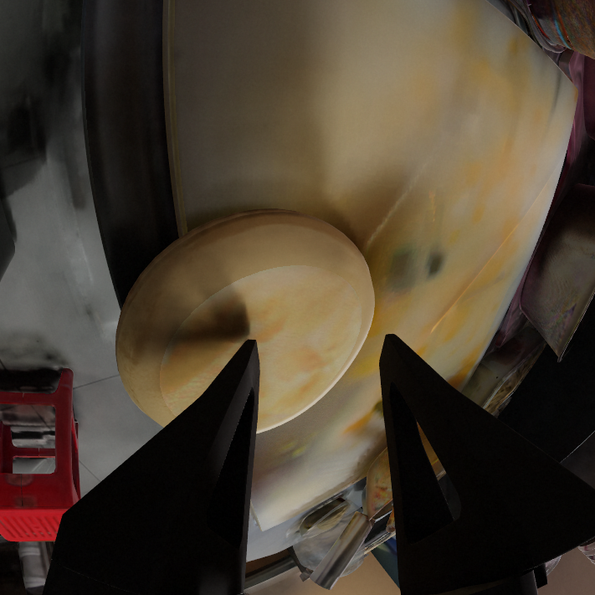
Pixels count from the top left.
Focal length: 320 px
In this image, the depth of the metal pan seen at (343, 557) is roughly 32.2 centimetres.
The point at (6, 442) appears at a camera distance of 77.3 centimetres.
Taking the point at (379, 60) as the reference, the dark metal container seen at (561, 318) is farther away by 20.4 centimetres.
Between the point at (15, 327) and the point at (497, 111), the nearer to the camera turns out to be the point at (497, 111).
The z-distance from the camera to the point at (412, 53) is 9.7 centimetres.
